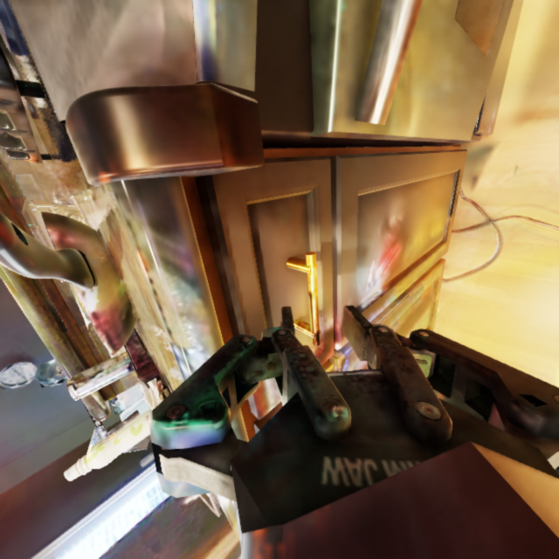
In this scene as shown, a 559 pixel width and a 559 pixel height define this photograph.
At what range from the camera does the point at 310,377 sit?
0.253ft

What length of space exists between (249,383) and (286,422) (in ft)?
0.153

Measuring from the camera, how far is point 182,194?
139 mm

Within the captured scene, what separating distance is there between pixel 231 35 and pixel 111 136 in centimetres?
6.3

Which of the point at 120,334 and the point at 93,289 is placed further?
the point at 120,334

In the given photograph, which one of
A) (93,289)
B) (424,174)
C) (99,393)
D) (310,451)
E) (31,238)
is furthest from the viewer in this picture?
(99,393)

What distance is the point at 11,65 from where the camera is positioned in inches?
12.13

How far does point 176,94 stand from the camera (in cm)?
9.0

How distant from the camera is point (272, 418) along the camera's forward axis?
73 millimetres

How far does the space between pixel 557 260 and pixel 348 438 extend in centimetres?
93.1

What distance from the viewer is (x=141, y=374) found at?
0.361 metres

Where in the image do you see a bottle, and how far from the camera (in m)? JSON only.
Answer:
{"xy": [125, 438], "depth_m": 0.505}

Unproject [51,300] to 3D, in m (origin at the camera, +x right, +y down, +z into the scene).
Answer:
(-0.568, 0.053, 0.567)

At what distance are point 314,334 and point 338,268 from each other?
0.346 ft

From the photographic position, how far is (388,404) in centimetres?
7.4

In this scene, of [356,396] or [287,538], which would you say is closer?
[287,538]

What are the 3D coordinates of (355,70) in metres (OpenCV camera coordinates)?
(0.064, -0.176, 0.192)

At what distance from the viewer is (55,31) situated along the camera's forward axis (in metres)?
0.099
